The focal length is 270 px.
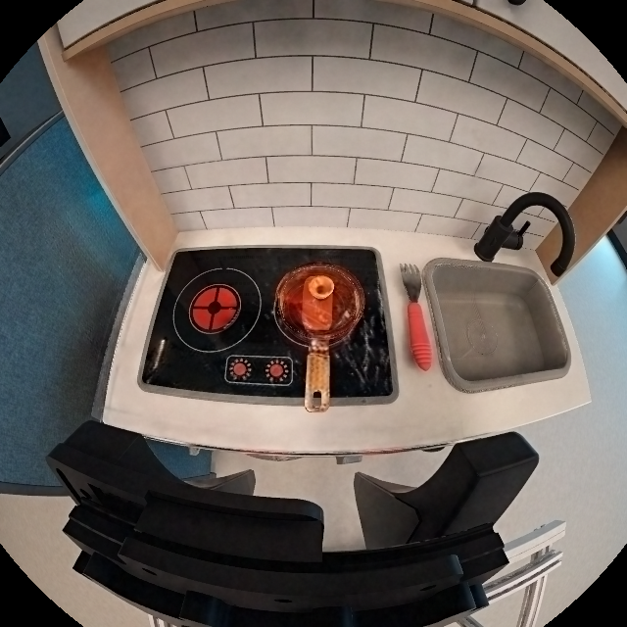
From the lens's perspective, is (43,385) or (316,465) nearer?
(43,385)

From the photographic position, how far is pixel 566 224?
0.613 feet

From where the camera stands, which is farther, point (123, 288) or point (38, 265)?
point (123, 288)

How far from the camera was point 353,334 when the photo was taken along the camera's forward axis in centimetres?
27.4

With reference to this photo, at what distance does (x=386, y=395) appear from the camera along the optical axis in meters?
0.245

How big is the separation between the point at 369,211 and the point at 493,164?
0.571 ft

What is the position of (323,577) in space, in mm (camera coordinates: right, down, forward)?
(1, 33, 22)

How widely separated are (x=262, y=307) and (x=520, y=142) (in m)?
0.363

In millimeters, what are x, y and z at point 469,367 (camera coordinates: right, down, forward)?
(220, 76, 328)

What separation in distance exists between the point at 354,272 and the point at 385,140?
156 millimetres

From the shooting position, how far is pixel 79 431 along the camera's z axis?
0.135ft

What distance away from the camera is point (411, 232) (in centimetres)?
35.3

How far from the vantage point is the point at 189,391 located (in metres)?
0.242

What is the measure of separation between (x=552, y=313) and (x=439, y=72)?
0.365 metres

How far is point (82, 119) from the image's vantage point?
0.122 metres

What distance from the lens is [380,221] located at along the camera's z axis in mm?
340

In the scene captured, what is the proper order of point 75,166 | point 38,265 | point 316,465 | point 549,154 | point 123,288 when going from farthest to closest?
point 316,465 → point 123,288 → point 75,166 → point 38,265 → point 549,154
